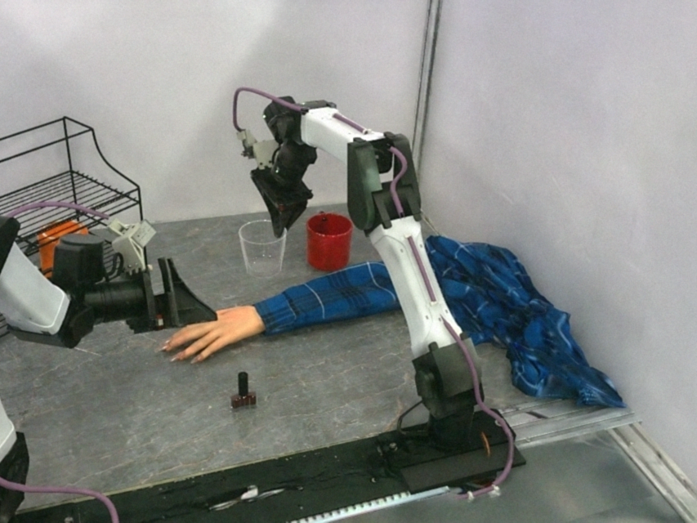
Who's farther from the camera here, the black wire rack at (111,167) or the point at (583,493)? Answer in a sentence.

Measured from the camera, the farther of the black wire rack at (111,167) and the point at (583,493) is the black wire rack at (111,167).

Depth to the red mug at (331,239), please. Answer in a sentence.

Looking through the camera, the red mug at (331,239) is about 1.53 m away.

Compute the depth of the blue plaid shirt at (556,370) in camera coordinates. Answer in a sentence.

In camera coordinates, the blue plaid shirt at (556,370) has a depth of 1.29 m.

